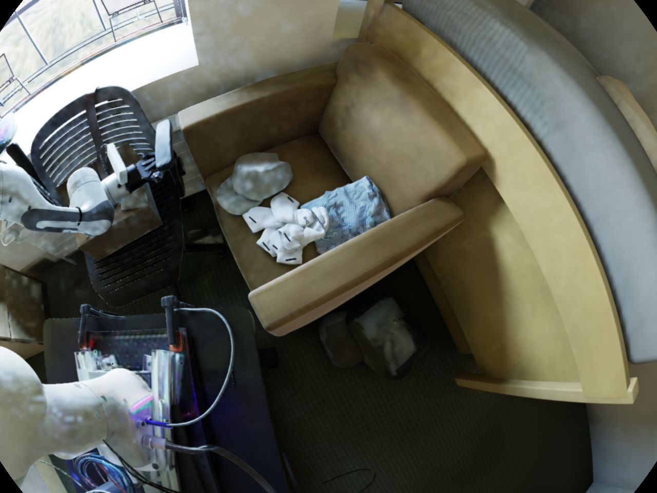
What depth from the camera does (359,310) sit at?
115.5cm

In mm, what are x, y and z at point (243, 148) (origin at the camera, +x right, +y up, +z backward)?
(-323, 372, -944)

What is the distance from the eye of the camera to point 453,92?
0.660 metres

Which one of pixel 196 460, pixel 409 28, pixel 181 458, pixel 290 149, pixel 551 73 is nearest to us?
pixel 181 458

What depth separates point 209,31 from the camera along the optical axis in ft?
2.015

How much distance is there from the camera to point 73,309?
103.5 cm

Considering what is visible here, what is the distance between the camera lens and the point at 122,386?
33.4 cm

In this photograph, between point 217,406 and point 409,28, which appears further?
point 409,28

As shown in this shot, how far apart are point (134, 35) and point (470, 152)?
1.462 m

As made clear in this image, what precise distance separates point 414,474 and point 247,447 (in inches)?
46.87

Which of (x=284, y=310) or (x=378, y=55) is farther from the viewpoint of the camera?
(x=378, y=55)

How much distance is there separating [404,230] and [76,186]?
84.9cm

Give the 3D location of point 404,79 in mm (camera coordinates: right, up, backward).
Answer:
(234, 515, -705)

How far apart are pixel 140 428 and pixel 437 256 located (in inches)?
47.00

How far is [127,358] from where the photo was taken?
424mm

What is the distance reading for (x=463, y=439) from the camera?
1.124m

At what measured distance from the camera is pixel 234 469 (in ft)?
1.321
